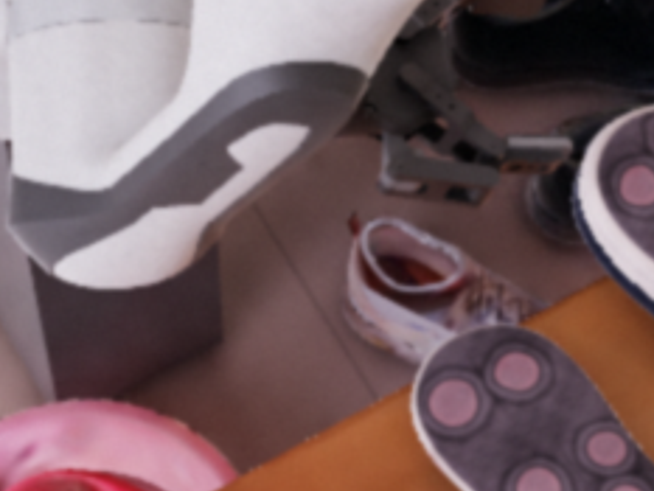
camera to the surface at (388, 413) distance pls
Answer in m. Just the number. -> 1.3
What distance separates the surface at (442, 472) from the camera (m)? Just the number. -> 1.3
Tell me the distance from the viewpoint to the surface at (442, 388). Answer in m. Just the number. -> 1.3
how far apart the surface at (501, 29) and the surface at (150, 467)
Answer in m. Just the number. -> 0.4
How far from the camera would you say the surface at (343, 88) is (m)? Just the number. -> 1.2
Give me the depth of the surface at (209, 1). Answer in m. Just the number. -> 1.2
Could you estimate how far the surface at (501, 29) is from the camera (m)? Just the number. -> 2.2
